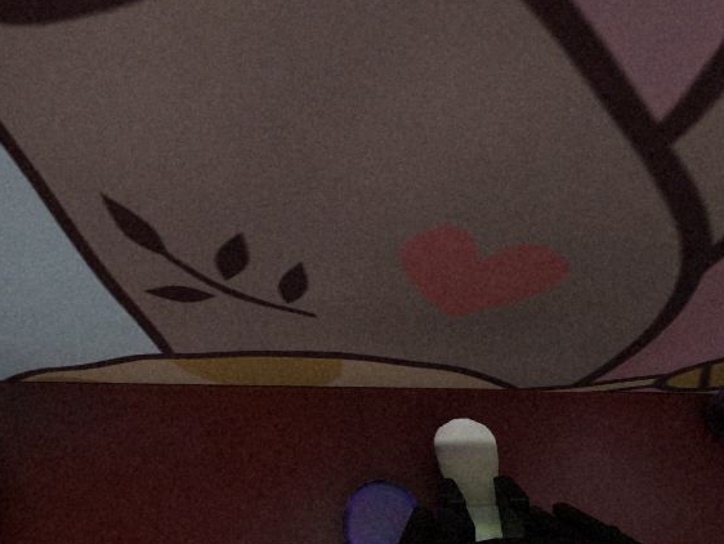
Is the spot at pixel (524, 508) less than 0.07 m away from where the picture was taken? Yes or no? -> No.
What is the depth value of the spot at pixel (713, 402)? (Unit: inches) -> Around 9.2 in.
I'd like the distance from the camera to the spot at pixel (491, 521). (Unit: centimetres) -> Around 16.8 cm.
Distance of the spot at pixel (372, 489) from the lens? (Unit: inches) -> Around 7.7 in.
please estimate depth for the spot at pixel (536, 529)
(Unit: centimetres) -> Around 14.7 cm.
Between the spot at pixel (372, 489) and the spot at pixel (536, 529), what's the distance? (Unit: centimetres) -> Around 7.2 cm.
